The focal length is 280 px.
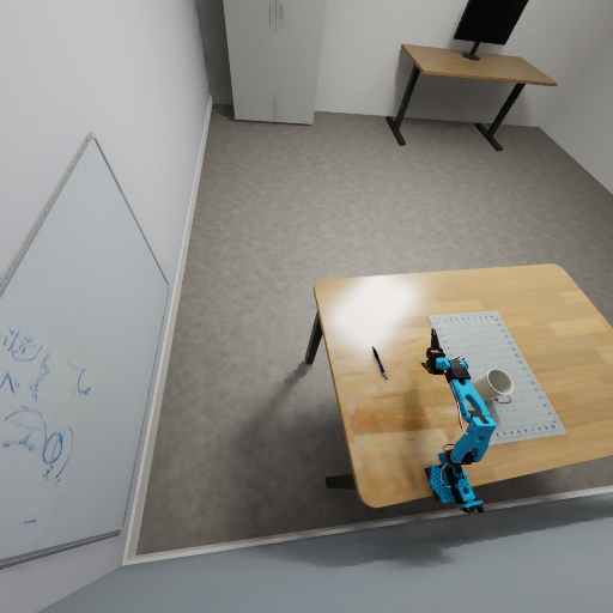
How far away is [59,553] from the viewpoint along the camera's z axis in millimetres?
770

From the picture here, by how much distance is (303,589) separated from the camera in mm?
631

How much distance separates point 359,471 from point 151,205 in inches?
61.54

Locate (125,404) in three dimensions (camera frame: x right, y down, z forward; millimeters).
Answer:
(-745, 401, 1136)

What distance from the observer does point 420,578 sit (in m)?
0.612

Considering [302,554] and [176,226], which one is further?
[176,226]

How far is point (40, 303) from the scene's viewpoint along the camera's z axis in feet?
2.378

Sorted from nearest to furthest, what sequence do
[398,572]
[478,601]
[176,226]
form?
[478,601] → [398,572] → [176,226]

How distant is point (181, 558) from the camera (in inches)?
42.72

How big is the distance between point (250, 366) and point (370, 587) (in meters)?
1.184

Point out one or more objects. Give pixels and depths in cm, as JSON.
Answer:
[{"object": "white mug", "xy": [486, 389], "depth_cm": 85.6}]

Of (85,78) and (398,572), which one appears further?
(85,78)

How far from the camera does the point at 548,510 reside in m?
1.149

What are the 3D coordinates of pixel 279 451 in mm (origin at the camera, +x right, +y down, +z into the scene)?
(-139, 752, 1431)

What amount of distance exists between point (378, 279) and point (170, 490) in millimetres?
1360

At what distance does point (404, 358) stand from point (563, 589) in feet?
1.909

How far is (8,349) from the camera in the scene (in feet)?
2.079

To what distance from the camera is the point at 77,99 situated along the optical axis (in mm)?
903
